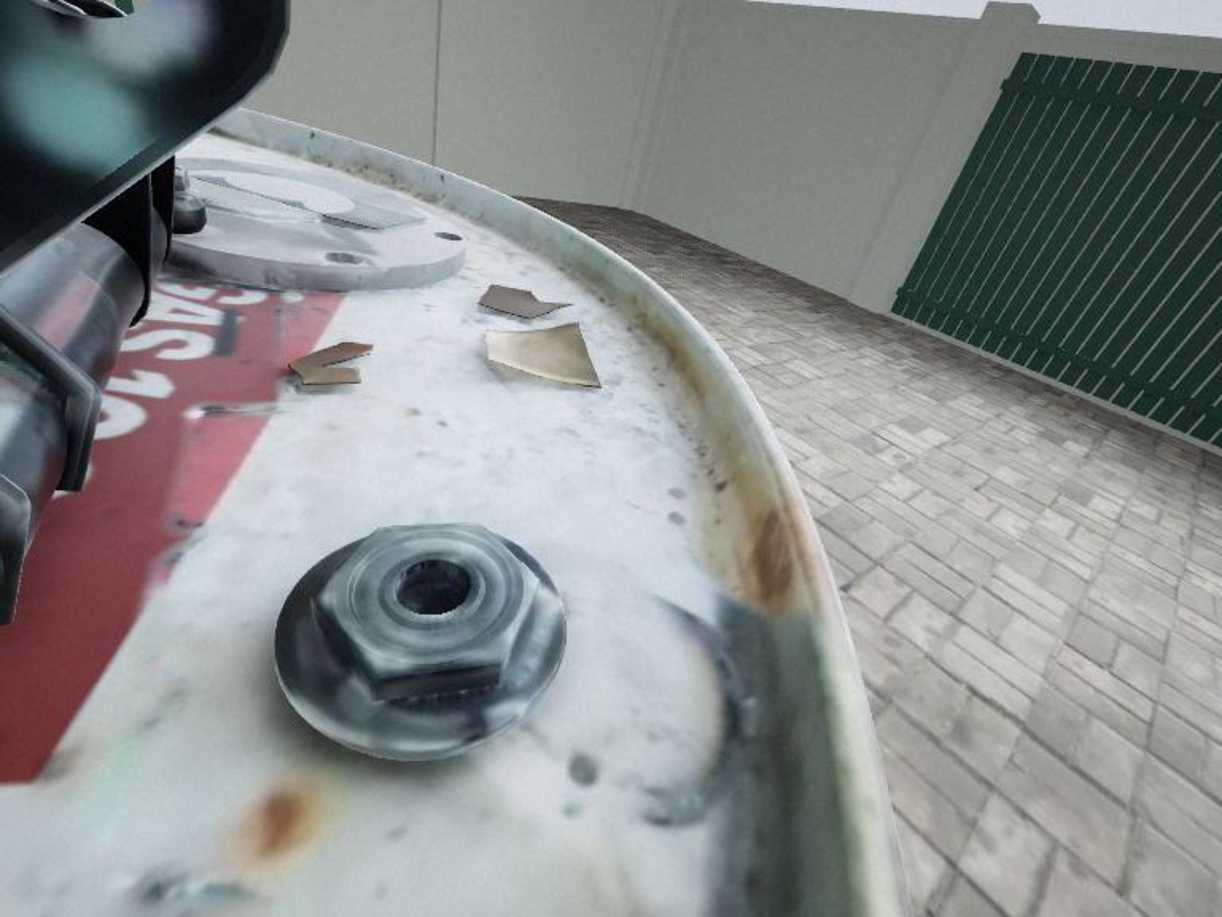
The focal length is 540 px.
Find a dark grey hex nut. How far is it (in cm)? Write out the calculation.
Location: (382, 650)
Endpoints: (273, 649), (566, 635)
Span in pixels = sqrt((566 - 273)^2 + (649 - 635)^2) = 293 px
Actual span: about 3.5 cm
Distance = focal length * actual span / span in pixels = 540 * 3.5 / 293 = 6.5 cm
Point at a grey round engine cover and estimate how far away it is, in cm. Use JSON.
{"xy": [260, 225], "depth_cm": 18.0}
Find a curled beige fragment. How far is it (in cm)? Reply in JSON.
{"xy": [556, 344], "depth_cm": 16.9}
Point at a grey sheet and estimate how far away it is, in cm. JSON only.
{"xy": [381, 204], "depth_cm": 23.5}
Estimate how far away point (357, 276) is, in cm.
17.0
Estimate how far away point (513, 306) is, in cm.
19.0
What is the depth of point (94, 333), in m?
0.09
